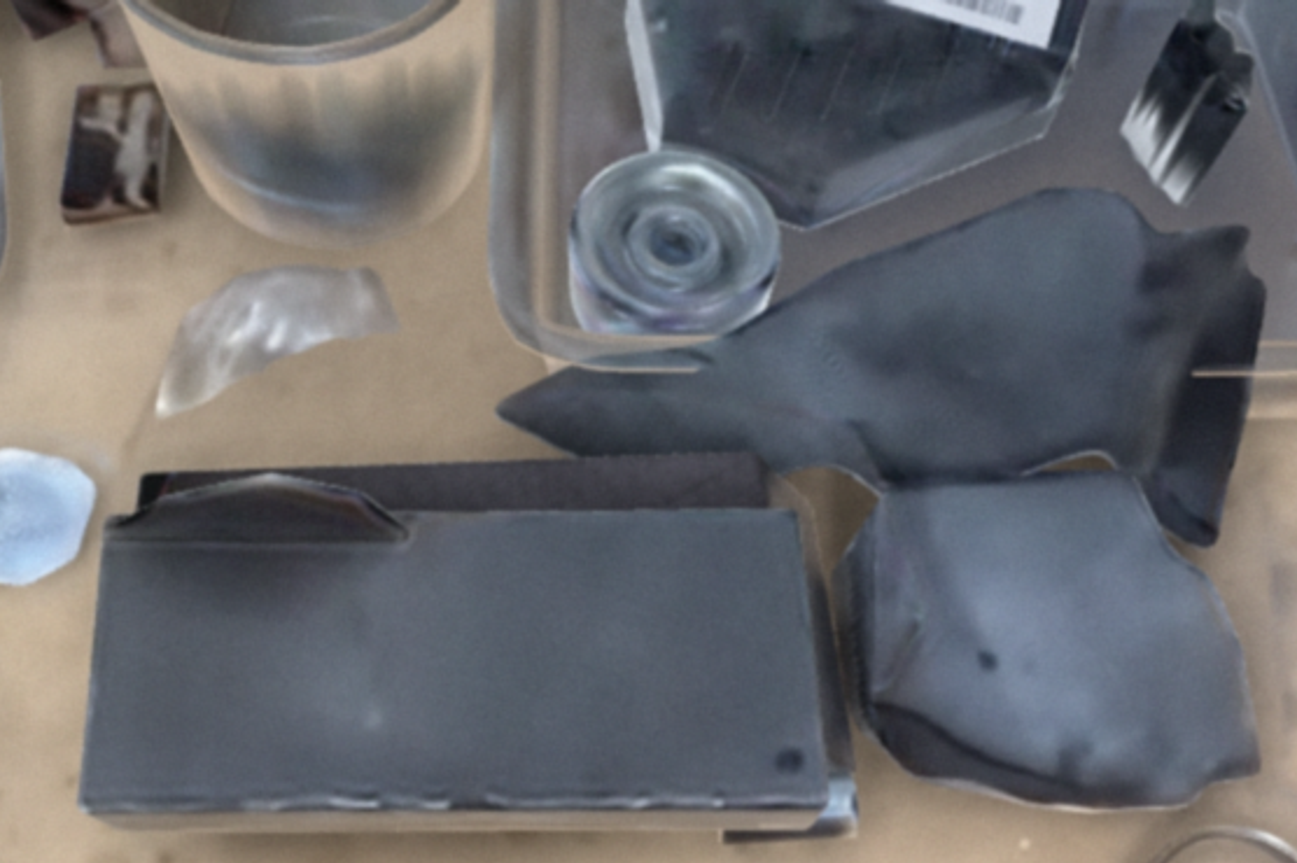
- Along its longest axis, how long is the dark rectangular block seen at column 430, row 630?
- 13.1 cm
